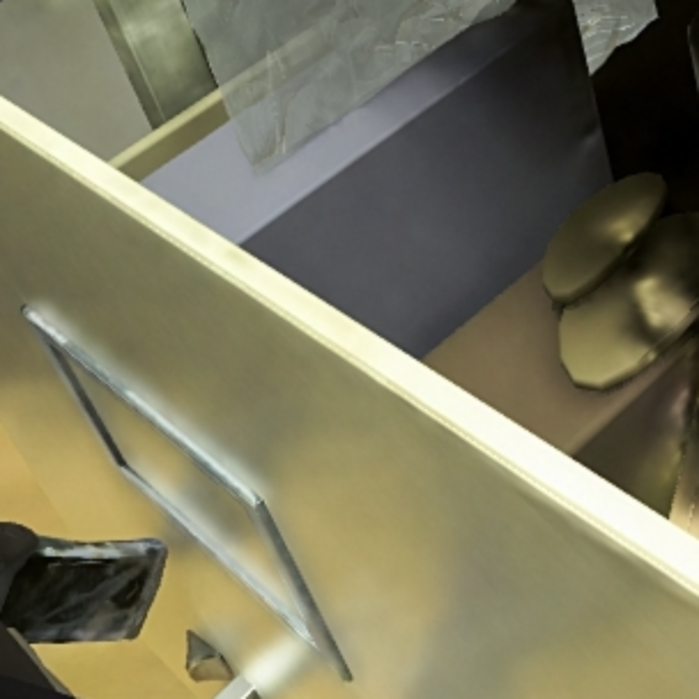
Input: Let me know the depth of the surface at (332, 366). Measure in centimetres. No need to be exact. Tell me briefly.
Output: Approximately 18 cm.
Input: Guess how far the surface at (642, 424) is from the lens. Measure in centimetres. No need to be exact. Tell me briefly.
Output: 39 cm or so.
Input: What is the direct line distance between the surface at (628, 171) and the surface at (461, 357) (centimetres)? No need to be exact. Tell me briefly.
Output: Estimated: 10 cm.
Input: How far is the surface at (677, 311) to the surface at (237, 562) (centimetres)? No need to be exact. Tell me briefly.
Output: Straight line: 15 cm.
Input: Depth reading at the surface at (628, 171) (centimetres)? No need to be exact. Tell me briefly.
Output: Estimated at 46 cm.
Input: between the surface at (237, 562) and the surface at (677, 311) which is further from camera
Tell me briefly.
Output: That's the surface at (677, 311).
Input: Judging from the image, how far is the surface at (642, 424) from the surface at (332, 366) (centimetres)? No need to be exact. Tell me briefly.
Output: I'd say 23 cm.
